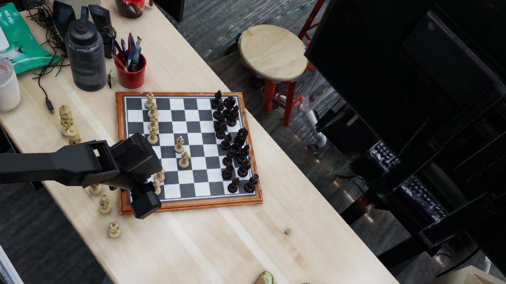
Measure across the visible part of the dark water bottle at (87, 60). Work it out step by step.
Real size: about 8.7 cm
Edges: (70, 63), (104, 59)
Size in pixels = sqrt((104 - 70)^2 + (63 - 59)^2) = 34 px
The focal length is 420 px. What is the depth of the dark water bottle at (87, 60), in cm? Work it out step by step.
Depth = focal length * real size / size in pixels = 420 * 8.7 / 34 = 107.5 cm
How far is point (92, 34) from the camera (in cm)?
103.1
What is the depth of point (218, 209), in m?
1.13
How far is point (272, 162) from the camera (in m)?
1.25
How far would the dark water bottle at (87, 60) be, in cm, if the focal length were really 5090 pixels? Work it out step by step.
Depth = focal length * real size / size in pixels = 5090 * 8.7 / 34 = 1302.4 cm
